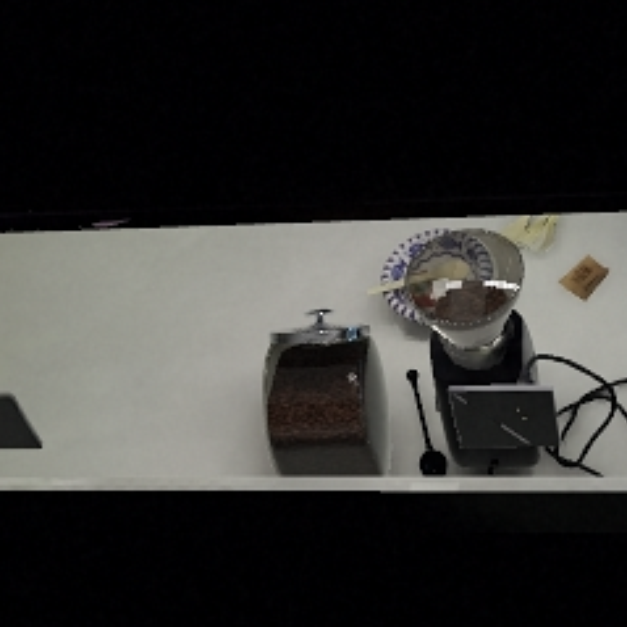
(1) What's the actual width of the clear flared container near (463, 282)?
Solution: That'd be about 0.14 metres.
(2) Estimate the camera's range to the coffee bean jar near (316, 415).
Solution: Estimated at 2.09 metres.
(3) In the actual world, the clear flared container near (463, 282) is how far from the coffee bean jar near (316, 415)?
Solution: That's roughly 0.27 metres.
